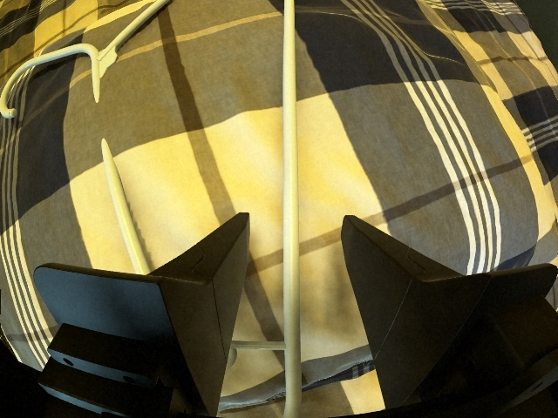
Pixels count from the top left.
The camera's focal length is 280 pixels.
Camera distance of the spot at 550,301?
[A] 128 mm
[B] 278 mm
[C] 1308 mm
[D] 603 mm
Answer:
B
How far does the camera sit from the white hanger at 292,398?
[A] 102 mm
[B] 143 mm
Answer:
A
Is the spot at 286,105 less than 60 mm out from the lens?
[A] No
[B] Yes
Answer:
A
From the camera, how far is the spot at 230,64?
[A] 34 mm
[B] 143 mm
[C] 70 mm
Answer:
B
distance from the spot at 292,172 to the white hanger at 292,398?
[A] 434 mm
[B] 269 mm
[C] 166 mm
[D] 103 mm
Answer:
D
